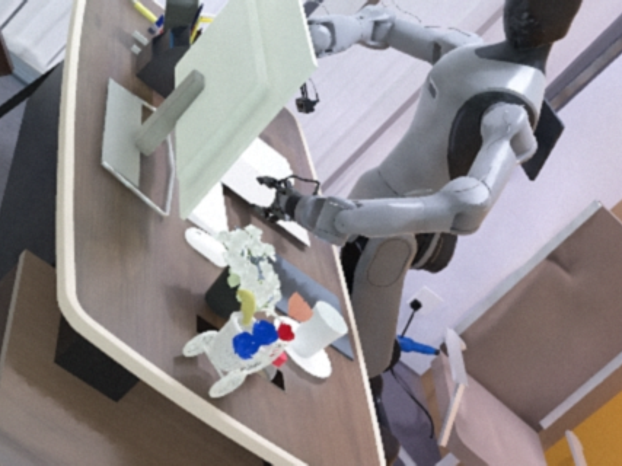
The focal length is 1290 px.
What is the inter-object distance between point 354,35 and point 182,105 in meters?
0.937

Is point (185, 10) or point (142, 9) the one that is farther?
point (142, 9)

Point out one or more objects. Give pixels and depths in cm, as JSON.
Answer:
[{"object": "white bicycle flower ornament", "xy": [255, 340], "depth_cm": 223.1}, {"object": "black pot", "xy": [226, 283], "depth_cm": 253.4}, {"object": "white saucer", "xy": [316, 363], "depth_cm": 273.5}, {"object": "monitor", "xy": [236, 96], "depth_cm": 255.5}, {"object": "white cup", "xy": [315, 332], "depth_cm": 266.8}]

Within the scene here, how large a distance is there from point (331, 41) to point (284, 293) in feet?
3.053

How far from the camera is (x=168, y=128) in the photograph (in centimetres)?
280.6

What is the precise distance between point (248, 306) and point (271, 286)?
204 millimetres

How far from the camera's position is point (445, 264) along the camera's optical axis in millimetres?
3573

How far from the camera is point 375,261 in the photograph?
3458 mm

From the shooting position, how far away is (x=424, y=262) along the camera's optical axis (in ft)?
11.633

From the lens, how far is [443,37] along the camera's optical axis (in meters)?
3.558

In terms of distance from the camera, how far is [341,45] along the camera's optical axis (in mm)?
3531

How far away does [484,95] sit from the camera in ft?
10.573

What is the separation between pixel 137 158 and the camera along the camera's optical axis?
109.77 inches

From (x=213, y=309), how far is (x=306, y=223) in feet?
1.441

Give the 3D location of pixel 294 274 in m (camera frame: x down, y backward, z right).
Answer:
(0.097, -2.998, -0.037)

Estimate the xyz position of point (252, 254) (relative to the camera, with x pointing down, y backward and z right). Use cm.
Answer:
(4.2, -255.4, -11.5)

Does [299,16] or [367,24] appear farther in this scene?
[367,24]

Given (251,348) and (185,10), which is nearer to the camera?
(251,348)
